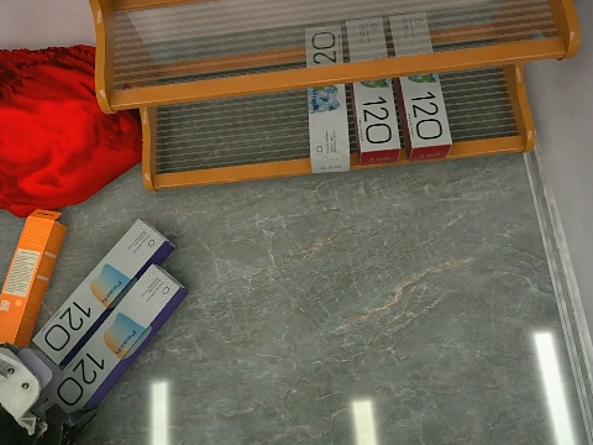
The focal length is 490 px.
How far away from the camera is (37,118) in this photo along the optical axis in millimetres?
589

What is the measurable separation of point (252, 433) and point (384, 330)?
0.192m

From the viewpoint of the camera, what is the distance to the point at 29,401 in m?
0.409

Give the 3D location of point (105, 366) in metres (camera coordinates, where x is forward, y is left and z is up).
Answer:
(0.547, 0.217, -0.163)

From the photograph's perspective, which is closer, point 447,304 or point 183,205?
point 447,304

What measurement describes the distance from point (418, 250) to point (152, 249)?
0.324m

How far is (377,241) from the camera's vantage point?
1.997 feet

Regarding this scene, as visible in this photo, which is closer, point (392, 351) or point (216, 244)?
point (392, 351)

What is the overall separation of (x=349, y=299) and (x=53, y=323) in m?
0.351

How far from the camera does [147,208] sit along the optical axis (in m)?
0.644

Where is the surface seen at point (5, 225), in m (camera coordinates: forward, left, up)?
(0.652, 0.396, -0.004)

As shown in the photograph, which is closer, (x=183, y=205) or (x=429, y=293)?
(x=429, y=293)

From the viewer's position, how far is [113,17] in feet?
1.767

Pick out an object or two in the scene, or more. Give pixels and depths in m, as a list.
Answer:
- orange box (42,230): 0.611 m

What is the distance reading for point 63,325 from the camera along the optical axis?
0.565 m

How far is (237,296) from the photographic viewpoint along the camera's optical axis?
60.1 centimetres

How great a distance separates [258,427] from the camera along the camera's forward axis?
0.555m

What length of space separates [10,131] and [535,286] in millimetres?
662
